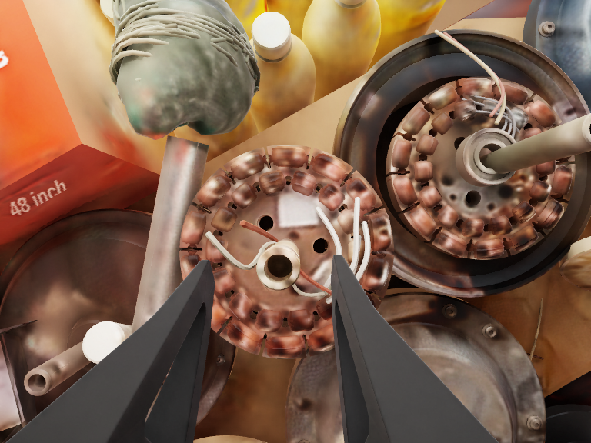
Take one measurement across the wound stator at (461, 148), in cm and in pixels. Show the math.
True size ~ 12.2 cm
Edge pixels: (400, 123), (571, 195)
Apparent size = sqrt((571 - 400)**2 + (195 - 123)**2) = 186 px
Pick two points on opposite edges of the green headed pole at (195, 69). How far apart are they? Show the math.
True size ~ 8.8 cm
Edge pixels: (108, 69), (259, 69)
Apparent size = 259 - 108 = 151 px
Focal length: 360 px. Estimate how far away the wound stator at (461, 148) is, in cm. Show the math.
Distance = focal length * true size / apparent size = 360 * 12.2 / 186 = 23.6 cm
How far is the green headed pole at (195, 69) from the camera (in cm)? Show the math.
Distance = focal length * true size / apparent size = 360 * 8.8 / 151 = 21.0 cm
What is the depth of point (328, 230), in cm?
21.5
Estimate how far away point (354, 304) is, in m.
0.099
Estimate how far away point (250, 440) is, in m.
0.288
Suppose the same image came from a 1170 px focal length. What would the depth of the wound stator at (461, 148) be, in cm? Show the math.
Distance = focal length * true size / apparent size = 1170 * 12.2 / 186 = 76.7 cm
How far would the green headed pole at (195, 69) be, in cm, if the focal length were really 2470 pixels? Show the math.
Distance = focal length * true size / apparent size = 2470 * 8.8 / 151 = 143.9 cm
